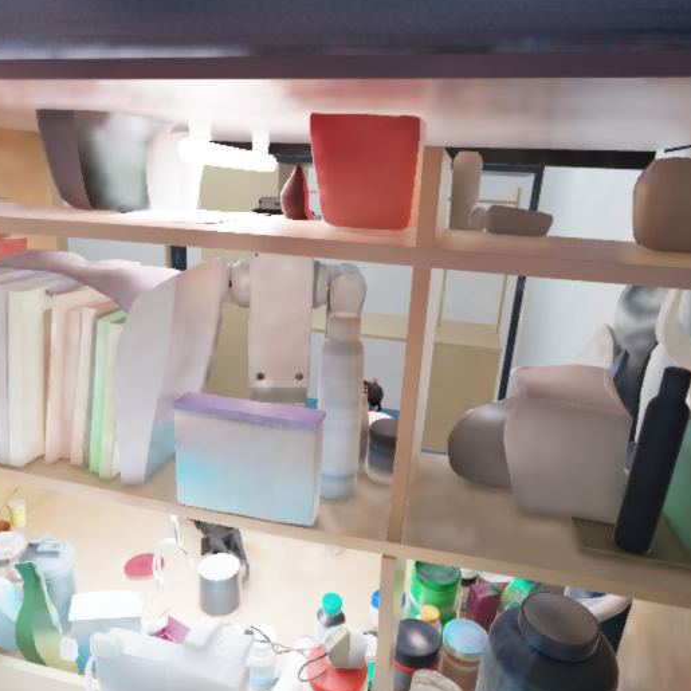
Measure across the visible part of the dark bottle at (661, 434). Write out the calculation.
Real size ≈ 23.4 cm
Edge pixels: (627, 551), (681, 367)
Size in pixels = √((681 − 627)² + (551 − 367)²) = 192 px
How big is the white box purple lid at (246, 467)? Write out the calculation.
Real size ≈ 19.8 cm
Edge pixels: (175, 461), (320, 474)
Size in pixels = √((320 − 175)² + (474 − 461)²) = 146 px
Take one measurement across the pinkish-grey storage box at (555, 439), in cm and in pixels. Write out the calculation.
Real size ≈ 15.4 cm
Edge pixels: (504, 434), (627, 446)
Size in pixels = √((627 − 504)² + (446 − 434)²) = 124 px
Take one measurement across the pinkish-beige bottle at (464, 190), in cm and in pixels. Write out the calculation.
Real size ≈ 10.4 cm
Edge pixels: (460, 230), (469, 151)
Size in pixels = √((469 − 460)² + (230 − 151)²) = 80 px
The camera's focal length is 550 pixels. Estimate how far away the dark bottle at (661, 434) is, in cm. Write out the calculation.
Depth = focal length × real size ÷ size in pixels = 550 × 23.4 ÷ 192 = 67.0 cm
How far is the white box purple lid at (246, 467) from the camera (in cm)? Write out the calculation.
Depth = focal length × real size ÷ size in pixels = 550 × 19.8 ÷ 146 = 74.6 cm
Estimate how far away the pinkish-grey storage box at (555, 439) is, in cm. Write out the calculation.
Depth = focal length × real size ÷ size in pixels = 550 × 15.4 ÷ 124 = 68.3 cm
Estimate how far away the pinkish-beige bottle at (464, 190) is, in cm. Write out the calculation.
Depth = focal length × real size ÷ size in pixels = 550 × 10.4 ÷ 80 = 71.5 cm
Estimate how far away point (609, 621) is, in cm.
102.6
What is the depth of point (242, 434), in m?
0.70
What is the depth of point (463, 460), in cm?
82.0
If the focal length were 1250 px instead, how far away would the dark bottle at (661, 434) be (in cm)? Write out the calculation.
Depth = focal length × real size ÷ size in pixels = 1250 × 23.4 ÷ 192 = 152.3 cm
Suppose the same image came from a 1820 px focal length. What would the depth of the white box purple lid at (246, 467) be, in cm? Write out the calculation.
Depth = focal length × real size ÷ size in pixels = 1820 × 19.8 ÷ 146 = 246.8 cm
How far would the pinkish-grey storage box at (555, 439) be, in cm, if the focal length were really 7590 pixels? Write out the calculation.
Depth = focal length × real size ÷ size in pixels = 7590 × 15.4 ÷ 124 = 942.6 cm
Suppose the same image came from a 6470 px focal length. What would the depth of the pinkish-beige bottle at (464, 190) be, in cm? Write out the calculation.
Depth = focal length × real size ÷ size in pixels = 6470 × 10.4 ÷ 80 = 841.1 cm
